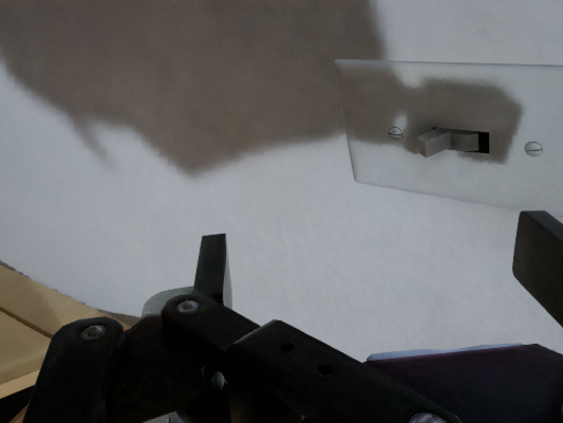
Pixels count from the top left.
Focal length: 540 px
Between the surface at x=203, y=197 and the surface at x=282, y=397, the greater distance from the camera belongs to the surface at x=203, y=197.
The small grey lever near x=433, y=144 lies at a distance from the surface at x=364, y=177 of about 52mm.
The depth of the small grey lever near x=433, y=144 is 234mm.
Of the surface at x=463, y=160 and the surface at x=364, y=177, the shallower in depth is the surface at x=463, y=160.
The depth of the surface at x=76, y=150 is 449mm.
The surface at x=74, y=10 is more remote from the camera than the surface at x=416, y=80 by 107mm.
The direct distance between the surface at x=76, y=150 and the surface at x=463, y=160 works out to 327mm.
